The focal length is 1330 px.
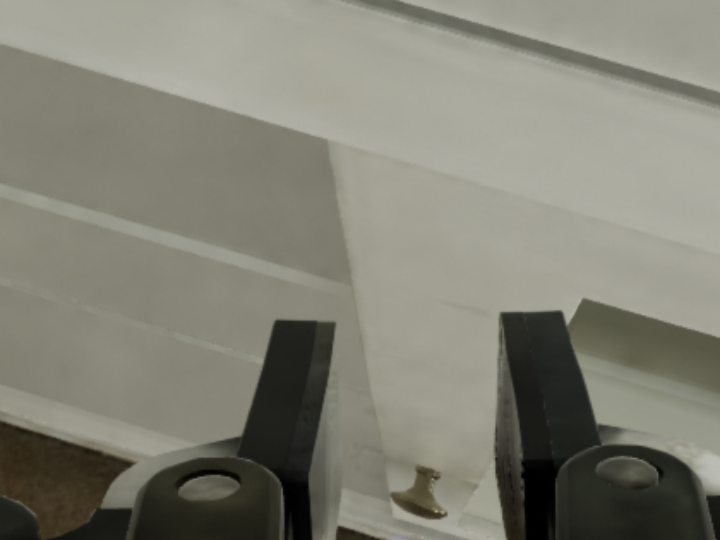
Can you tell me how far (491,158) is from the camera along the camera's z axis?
20.9 cm

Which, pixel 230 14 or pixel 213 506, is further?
pixel 230 14

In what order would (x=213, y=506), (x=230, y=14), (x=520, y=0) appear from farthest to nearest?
(x=230, y=14) > (x=520, y=0) > (x=213, y=506)

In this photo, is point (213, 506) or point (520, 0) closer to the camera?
point (213, 506)

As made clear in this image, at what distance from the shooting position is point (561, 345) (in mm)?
137

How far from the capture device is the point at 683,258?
229 mm

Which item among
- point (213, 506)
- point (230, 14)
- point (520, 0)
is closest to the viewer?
point (213, 506)

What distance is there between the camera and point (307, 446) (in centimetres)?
12.1

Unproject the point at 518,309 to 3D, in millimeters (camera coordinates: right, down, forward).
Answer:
(36, 9, 300)

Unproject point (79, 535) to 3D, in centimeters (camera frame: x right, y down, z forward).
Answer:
(-2.4, 2.2, 11.3)

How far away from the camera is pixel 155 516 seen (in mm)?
104

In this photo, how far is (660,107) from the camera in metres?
0.170

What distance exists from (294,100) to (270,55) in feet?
0.052

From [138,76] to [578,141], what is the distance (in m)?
0.078

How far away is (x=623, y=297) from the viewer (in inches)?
10.42

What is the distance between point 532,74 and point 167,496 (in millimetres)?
88

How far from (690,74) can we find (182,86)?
98 mm

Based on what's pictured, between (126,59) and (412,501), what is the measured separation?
48.4cm

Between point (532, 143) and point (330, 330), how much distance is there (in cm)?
6.4

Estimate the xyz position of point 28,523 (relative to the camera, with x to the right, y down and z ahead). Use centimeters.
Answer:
(-2.6, 2.0, 10.4)

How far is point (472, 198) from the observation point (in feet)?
0.768

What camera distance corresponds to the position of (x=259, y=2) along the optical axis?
18.0 centimetres
